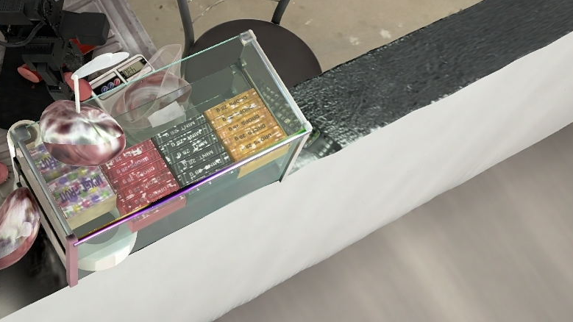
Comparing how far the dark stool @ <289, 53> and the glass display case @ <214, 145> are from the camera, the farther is the dark stool.
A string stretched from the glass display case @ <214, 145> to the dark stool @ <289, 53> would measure 2.9 feet.
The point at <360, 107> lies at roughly 6.4 feet from the camera.
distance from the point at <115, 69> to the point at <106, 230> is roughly 2.0 feet
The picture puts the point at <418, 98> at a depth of 6.5 feet.
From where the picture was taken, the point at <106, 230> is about 4.9 feet away.
